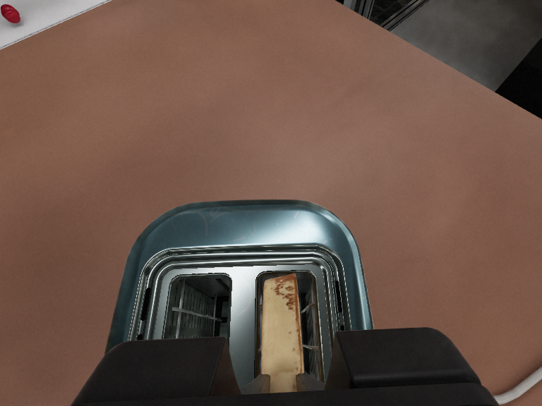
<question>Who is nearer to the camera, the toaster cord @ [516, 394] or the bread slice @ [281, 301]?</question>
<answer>bread slice</answer>
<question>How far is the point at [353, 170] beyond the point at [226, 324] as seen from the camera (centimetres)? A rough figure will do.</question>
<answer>13</answer>
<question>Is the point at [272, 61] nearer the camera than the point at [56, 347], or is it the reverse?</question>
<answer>point at [56, 347]</answer>
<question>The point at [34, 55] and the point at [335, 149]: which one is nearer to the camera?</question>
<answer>point at [335, 149]</answer>
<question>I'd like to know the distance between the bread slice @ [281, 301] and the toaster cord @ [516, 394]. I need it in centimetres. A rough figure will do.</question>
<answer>32</answer>
